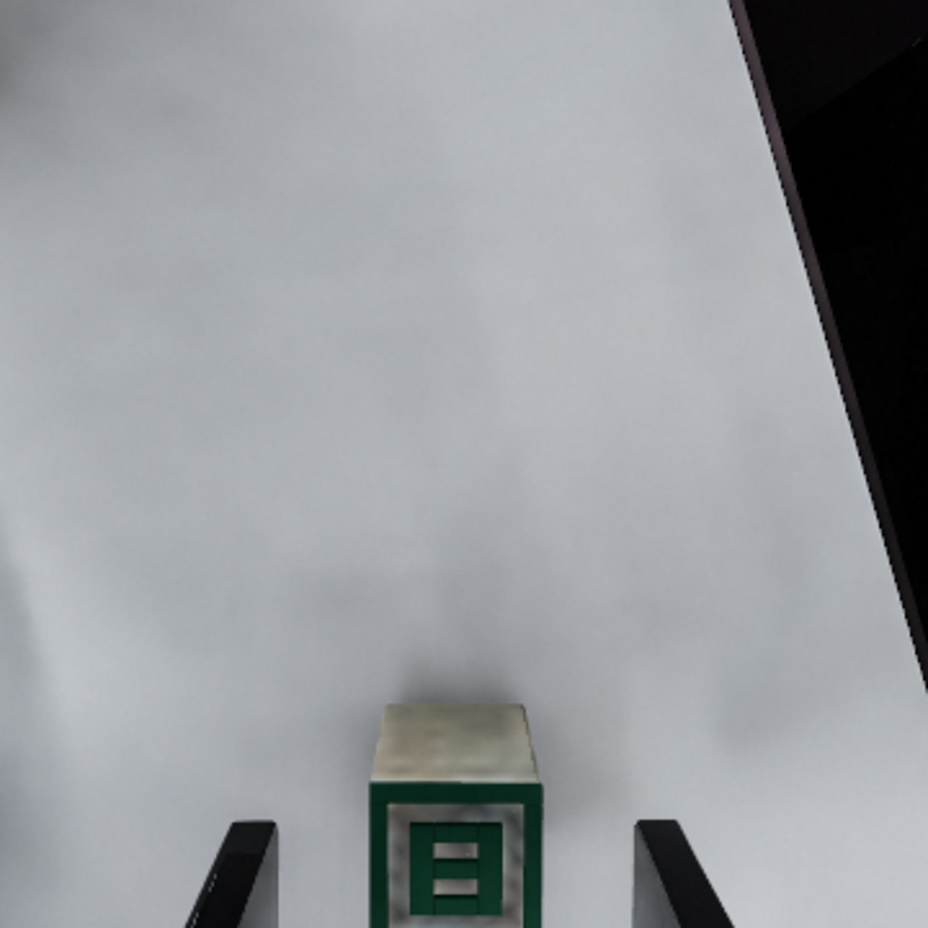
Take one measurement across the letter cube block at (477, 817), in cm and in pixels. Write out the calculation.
True span ≈ 2.8 cm
Edges: (369, 817), (543, 817)
Span in the image = 543 - 369 = 174 px
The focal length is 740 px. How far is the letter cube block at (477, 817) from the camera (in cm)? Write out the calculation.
Distance = focal length * true span / span in the image = 740 * 2.8 / 174 = 11.9 cm
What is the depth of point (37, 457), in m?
0.146
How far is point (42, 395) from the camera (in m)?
0.146
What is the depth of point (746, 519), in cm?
14.5
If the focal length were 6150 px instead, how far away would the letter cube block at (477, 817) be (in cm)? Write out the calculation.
Distance = focal length * true span / span in the image = 6150 * 2.8 / 174 = 99.0 cm
